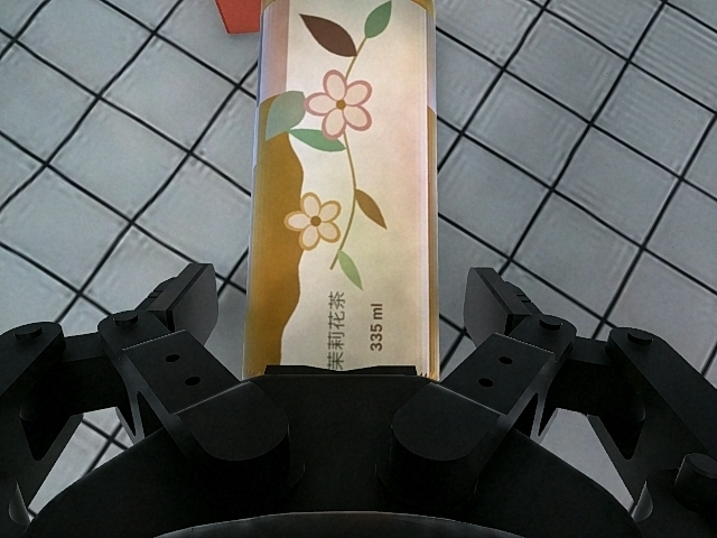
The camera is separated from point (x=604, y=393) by 10.2 cm.
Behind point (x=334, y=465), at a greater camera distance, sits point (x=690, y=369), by 2.5 cm.
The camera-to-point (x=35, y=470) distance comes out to 8.6 cm.
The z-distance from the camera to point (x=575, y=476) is 6.5 cm.
